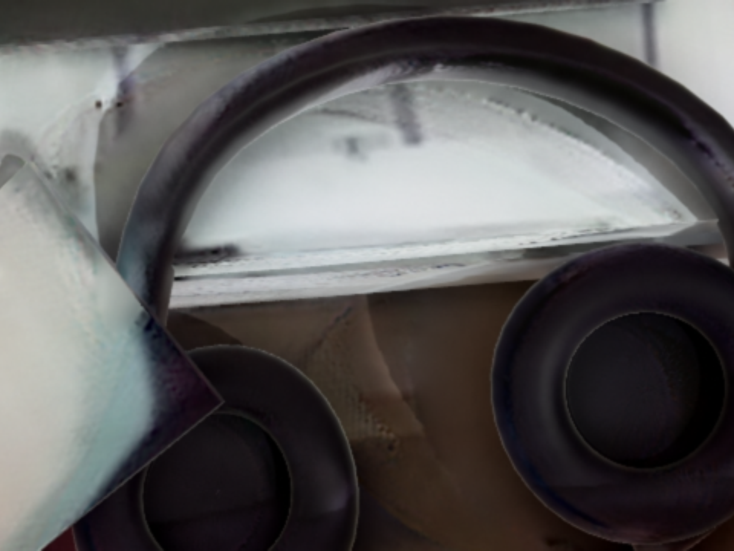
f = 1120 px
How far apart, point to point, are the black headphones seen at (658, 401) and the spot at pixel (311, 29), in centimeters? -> 13.8 centimeters.
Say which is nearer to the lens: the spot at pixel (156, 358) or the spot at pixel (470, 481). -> The spot at pixel (156, 358).
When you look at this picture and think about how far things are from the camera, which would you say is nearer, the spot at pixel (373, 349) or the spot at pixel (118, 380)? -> The spot at pixel (118, 380).
